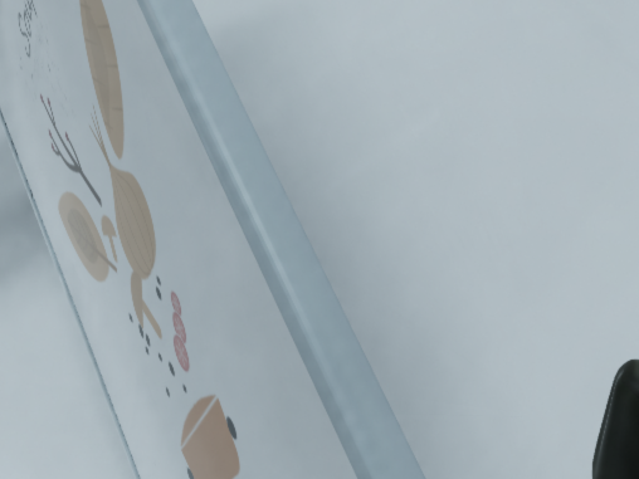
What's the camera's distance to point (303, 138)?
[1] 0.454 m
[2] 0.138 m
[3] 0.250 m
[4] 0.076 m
1
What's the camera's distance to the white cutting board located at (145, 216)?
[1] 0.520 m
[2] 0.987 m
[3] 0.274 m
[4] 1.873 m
3
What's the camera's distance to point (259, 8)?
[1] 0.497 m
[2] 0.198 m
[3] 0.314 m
1
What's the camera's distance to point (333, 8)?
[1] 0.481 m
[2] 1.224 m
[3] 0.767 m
1
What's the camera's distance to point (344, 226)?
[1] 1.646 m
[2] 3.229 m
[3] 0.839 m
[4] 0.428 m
4
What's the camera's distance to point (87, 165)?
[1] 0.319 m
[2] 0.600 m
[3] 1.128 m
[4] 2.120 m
1
